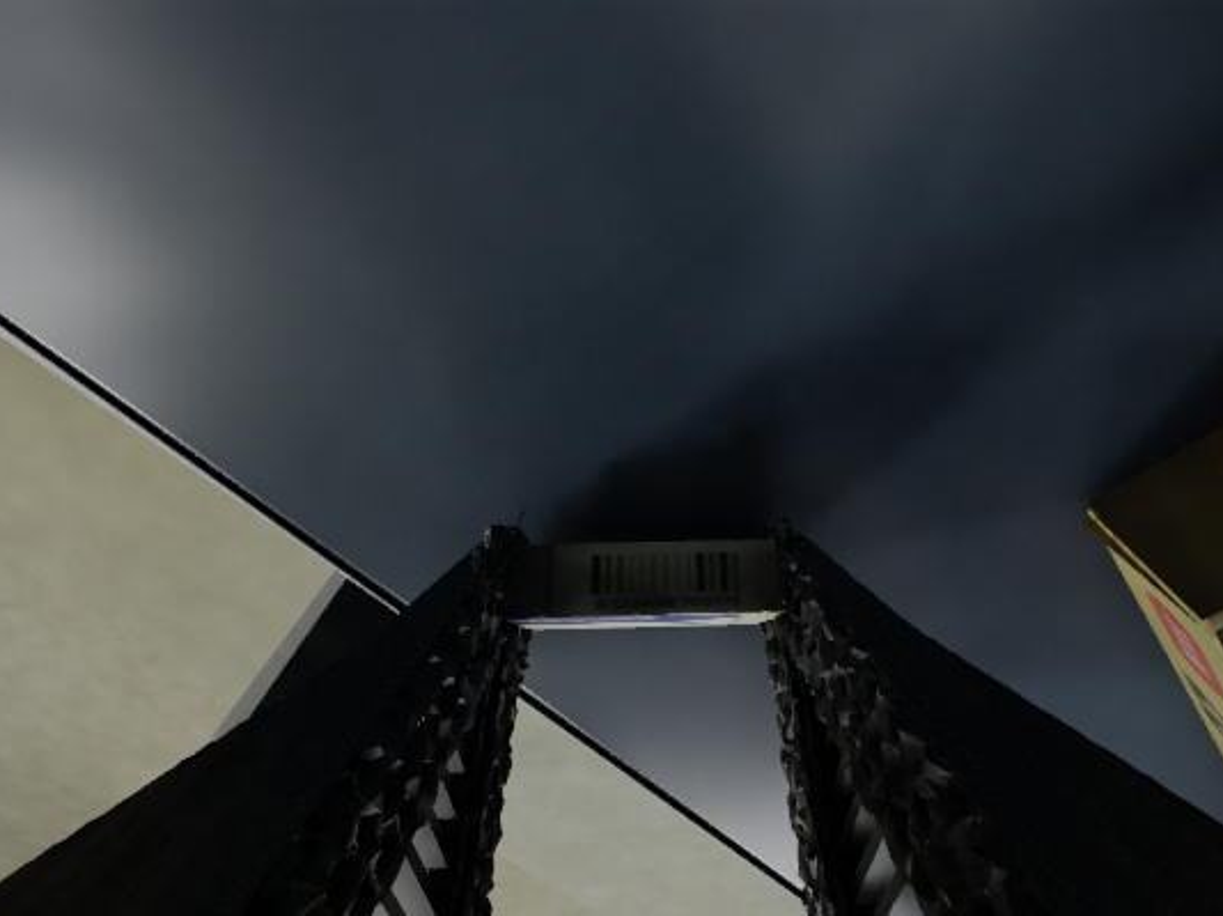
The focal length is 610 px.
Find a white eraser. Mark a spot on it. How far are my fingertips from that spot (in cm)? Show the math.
Where the fingertips would meet: at (645, 554), depth ≈ 10.0 cm
White eraser: at (625, 577), depth ≈ 8.8 cm
Forward = object depth - fingertip depth = 8.8 - 10.0 = -1.2 cm
Right of the fingertips ≈ -0.2 cm
Down from the fingertips ≈ 0.1 cm
Total distance = √(forward² + right² + down²) = √((-1.2)² + (-0.2)² + 0.1²) = 1.2 cm
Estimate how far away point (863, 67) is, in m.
0.075
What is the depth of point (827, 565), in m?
0.080
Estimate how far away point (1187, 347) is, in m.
0.092
